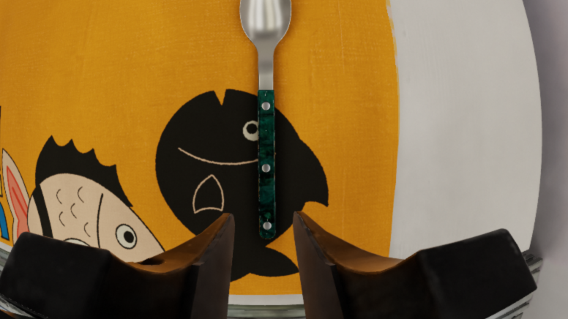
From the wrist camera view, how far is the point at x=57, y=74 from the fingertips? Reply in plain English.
Around 244 millimeters, I'd say.
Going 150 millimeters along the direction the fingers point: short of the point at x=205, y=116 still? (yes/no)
No.
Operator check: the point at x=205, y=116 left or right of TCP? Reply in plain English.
Confirmed: left.
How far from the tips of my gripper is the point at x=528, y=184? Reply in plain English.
The fingertips are 329 millimeters from the point at x=528, y=184.
